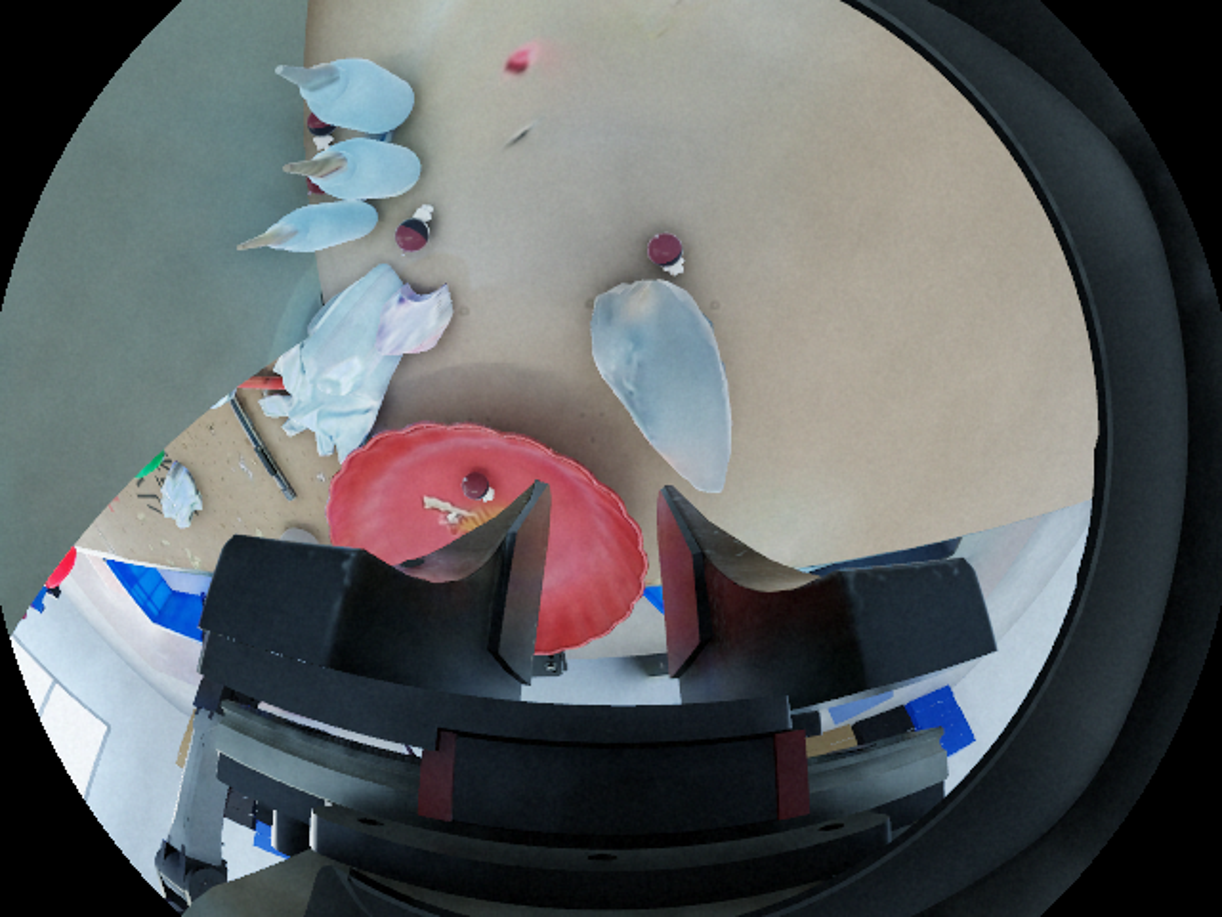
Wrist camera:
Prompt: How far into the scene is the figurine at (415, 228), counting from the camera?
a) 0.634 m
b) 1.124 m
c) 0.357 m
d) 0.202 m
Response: d)

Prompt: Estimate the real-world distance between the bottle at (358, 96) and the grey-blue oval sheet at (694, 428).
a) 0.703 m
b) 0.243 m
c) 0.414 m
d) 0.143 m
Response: b)

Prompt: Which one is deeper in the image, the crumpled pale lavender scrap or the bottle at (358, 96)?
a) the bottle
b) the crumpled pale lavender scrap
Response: b)

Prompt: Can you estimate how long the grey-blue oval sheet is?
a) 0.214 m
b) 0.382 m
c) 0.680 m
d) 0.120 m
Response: d)

